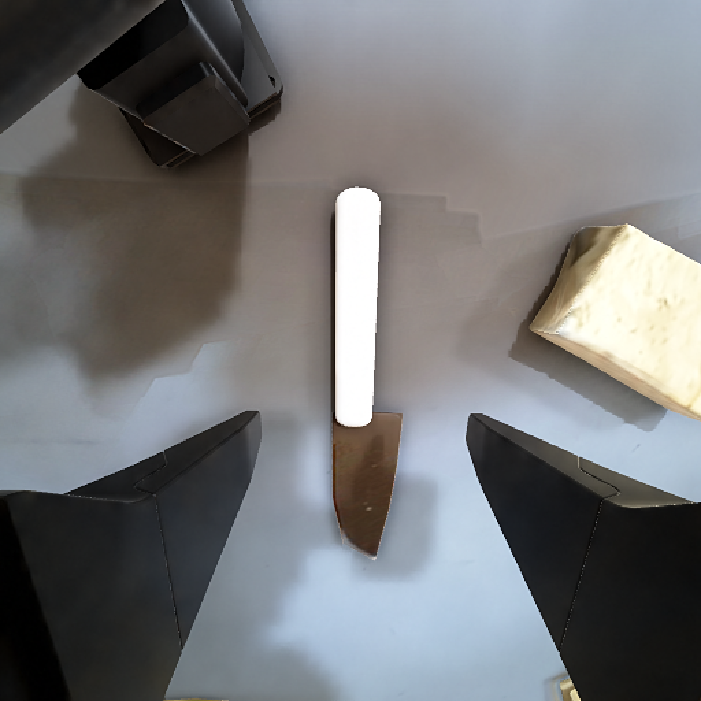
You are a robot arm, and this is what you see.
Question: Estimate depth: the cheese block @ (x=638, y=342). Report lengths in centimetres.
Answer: roughly 15.0 centimetres

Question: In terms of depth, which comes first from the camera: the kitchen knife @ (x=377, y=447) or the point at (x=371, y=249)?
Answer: the point at (x=371, y=249)

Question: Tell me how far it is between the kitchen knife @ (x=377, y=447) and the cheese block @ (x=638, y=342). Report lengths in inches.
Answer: roughly 5.2 inches

